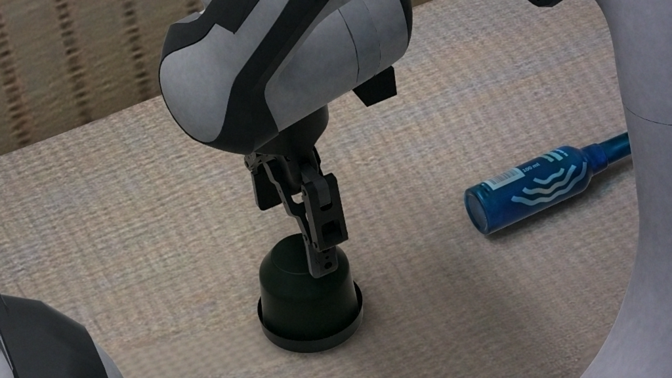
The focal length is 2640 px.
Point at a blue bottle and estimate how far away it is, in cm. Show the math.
Position in the image: (573, 165)
Edges: (468, 215), (605, 153)
Span in the image = √((605 - 468)² + (215 - 153)²) = 150 px
Physical span ≈ 12.4 cm
Depth = focal length × physical span / span in the image = 2640 × 12.4 / 150 = 218.2 cm
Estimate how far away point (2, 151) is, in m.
2.437
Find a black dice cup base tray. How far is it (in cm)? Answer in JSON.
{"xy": [317, 346], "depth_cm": 204.6}
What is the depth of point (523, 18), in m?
2.341
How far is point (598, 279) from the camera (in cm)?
208.2
